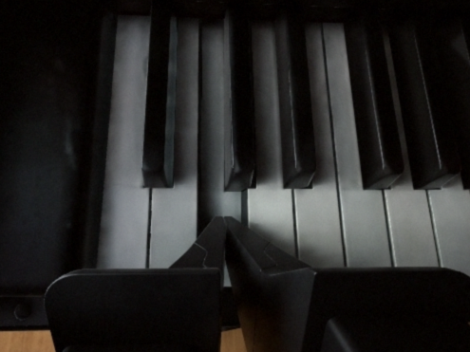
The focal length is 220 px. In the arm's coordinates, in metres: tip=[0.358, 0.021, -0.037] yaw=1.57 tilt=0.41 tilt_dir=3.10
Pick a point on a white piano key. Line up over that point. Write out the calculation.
White piano key: at (210, 173)
Spot straight below the gripper: (221, 225)
Error right in the image ≈ -0.005 m
Error up in the image ≈ 0.027 m
Image right, in the arm's axes = (cos(yaw), sin(yaw)) = (cos(1.57), sin(1.57)) = (0.001, 1.000)
Image up, in the arm's axes = (-sin(yaw), cos(yaw)) = (-1.000, 0.001)
Move = error right × image right + error up × image up = -0.005 × (0.001, 1.000) + 0.027 × (-1.000, 0.001) = (-0.027, -0.005) m
New position = tip + move = (0.358, 0.021) + (-0.027, -0.005) = (0.331, 0.016) m
Distance to move = √((-0.027)² + (-0.005)²) = 0.027 m
Lined up to begin with (within 0.02 m)? 0.027 ≥ 0.02, so no
